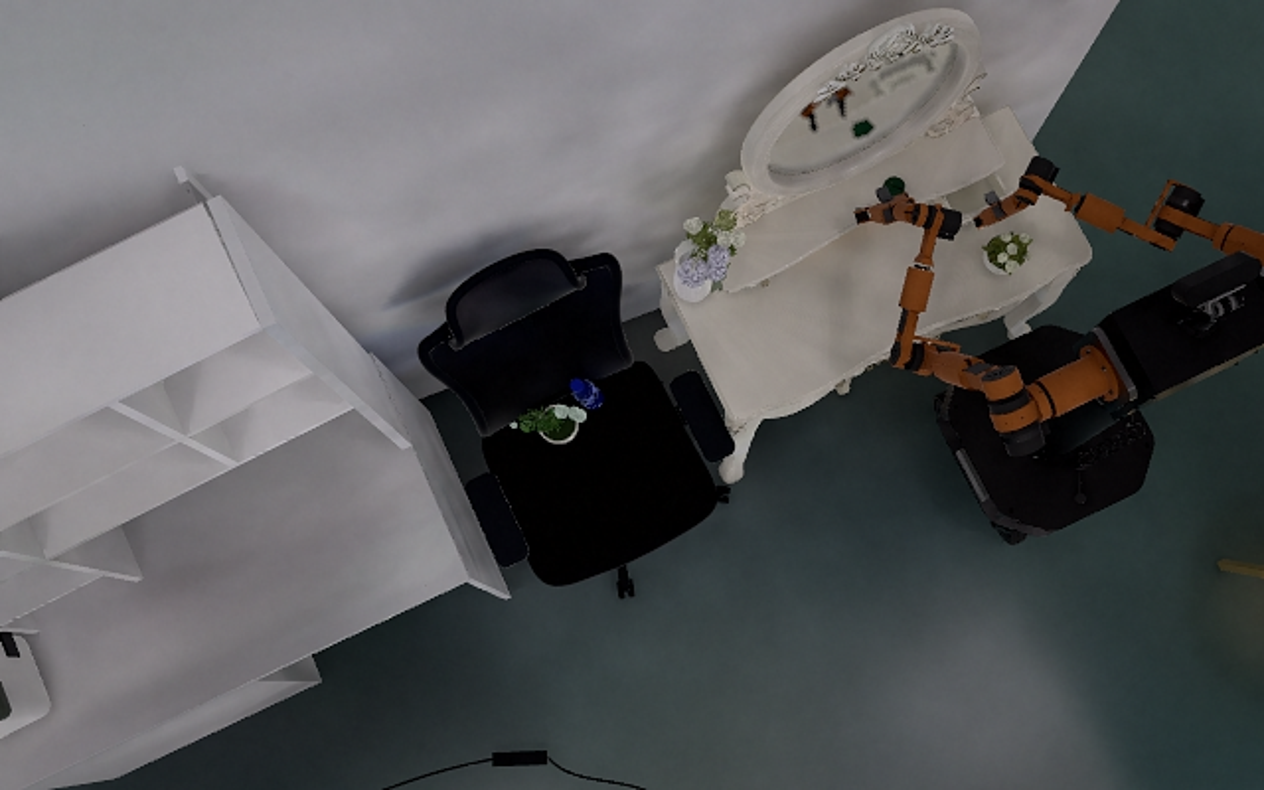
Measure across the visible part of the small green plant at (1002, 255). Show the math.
Actual span ~ 12.1 cm
Endpoints: (988, 268), (1026, 235)
Span in the image = sqrt((1026 - 988)**2 + (268 - 235)**2) = 50 px
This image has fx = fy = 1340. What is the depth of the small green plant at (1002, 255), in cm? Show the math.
Distance = focal length * actual span / span in the image = 1340 * 12.1 / 50 = 324.3 cm
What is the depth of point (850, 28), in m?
2.710
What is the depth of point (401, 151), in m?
2.491
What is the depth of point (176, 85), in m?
2.015
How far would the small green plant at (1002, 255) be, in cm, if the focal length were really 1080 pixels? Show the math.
Distance = focal length * actual span / span in the image = 1080 * 12.1 / 50 = 261.4 cm
